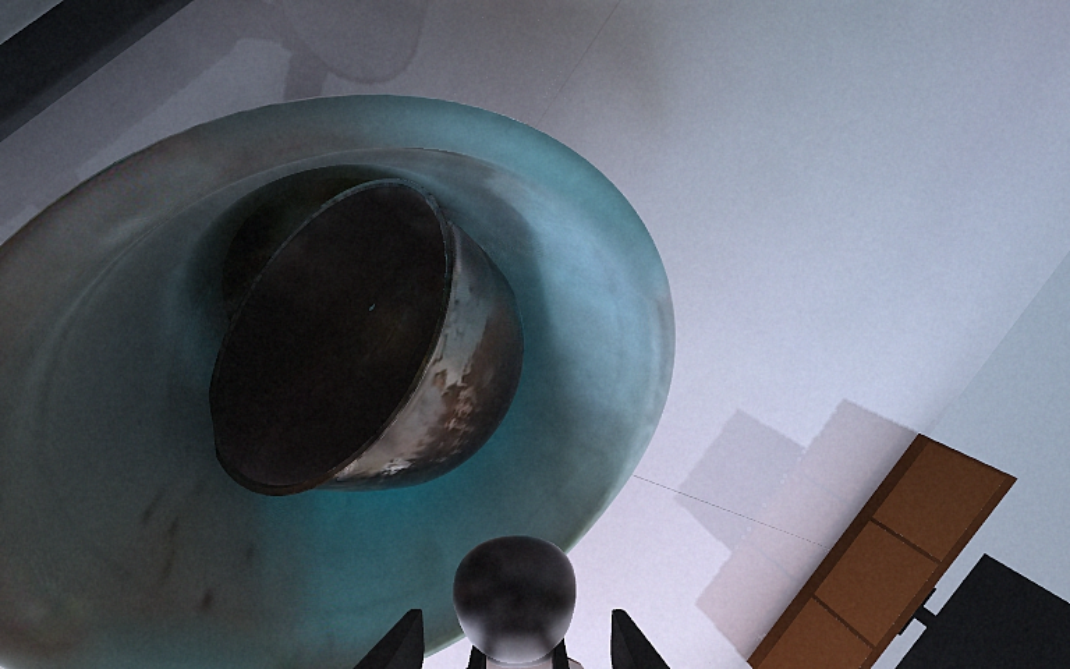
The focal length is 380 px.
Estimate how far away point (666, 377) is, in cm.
28.3
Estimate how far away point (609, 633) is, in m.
1.26
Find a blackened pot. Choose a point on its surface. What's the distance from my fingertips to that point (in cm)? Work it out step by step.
Where the fingertips would meet: at (517, 629), depth ≈ 9.7 cm
Blackened pot: at (351, 414), depth ≈ 43.1 cm
Ahead = object depth - fingertip depth = 43.1 - 9.7 = 33.4 cm
Right of the fingertips ≈ -20.3 cm
Down from the fingertips ≈ 1.5 cm
Distance = sqrt(ahead^2 + right^2 + down^2) = sqrt(33.4^2 + (-20.3)^2 + 1.5^2) = 39.1 cm
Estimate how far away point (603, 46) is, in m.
0.48
